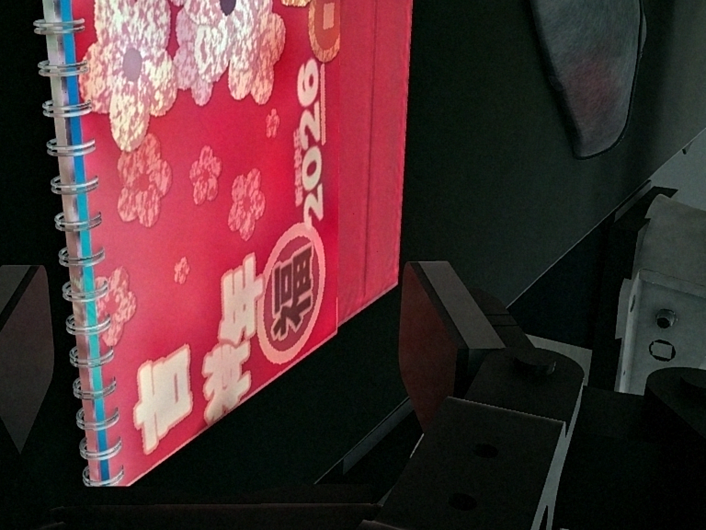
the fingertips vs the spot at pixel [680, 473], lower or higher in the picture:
higher
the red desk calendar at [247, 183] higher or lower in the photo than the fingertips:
higher
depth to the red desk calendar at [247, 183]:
30.1 centimeters
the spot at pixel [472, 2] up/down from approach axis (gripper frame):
up: 3.0 centimeters
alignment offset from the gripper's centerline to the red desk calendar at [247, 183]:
right: 0.6 centimeters, then down: 1.7 centimeters
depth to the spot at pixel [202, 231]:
28.6 centimeters
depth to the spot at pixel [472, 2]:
44.9 centimeters
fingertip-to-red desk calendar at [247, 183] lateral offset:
right: 0.6 centimeters
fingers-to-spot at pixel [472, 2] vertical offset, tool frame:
up: 3.0 centimeters
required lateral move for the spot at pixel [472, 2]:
right
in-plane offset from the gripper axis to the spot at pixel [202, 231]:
left: 0.8 centimeters, then down: 2.7 centimeters
